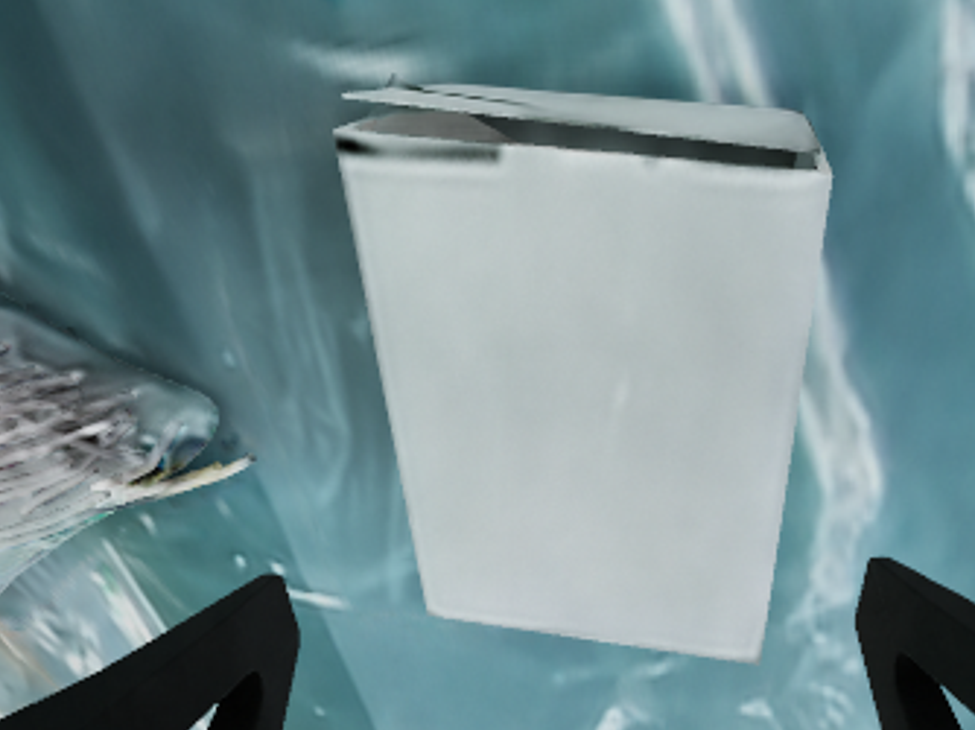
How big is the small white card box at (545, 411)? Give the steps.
Real span ≈ 11.7 cm
Edge pixels: (515, 627), (591, 93)
Apparent span = sqrt((591 - 515)^2 + (627 - 93)^2) = 539 px
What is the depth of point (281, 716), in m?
0.11
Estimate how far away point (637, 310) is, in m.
0.14
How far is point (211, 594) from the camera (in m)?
0.29
